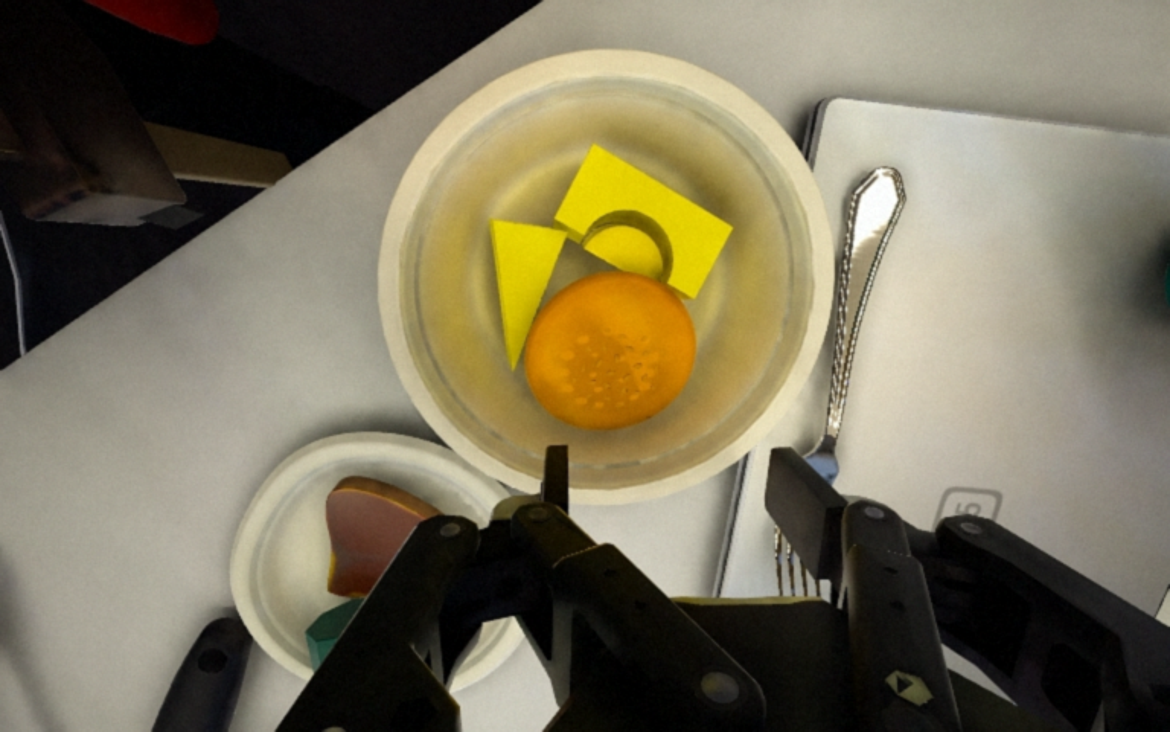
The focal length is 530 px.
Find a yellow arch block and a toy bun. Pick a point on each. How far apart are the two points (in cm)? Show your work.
Yellow arch block: at (617, 189), depth ≈ 19.3 cm
Toy bun: at (610, 362), depth ≈ 20.1 cm
Gap in the image plane ≈ 6.3 cm
Depth gap = 20.1 − 19.3 = 0.8 cm
Distance = √(gap in the image plane² + depth gap²) = √(6.3² + 0.8²) = 6.4 cm
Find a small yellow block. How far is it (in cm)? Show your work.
Position in the image: (628, 244)
Opposite edges: (588, 235), (662, 260)
Apparent size = √((662 − 588)² + (260 − 235)²) = 78 px
Physical size ≈ 3.1 cm
Distance = focal length × physical size ÷ apparent size = 530 × 3.1 ÷ 78 = 21.1 cm
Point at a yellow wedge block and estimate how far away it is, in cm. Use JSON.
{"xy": [518, 269], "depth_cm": 20.0}
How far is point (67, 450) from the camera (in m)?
0.254
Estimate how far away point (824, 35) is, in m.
0.213
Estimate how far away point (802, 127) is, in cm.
22.2
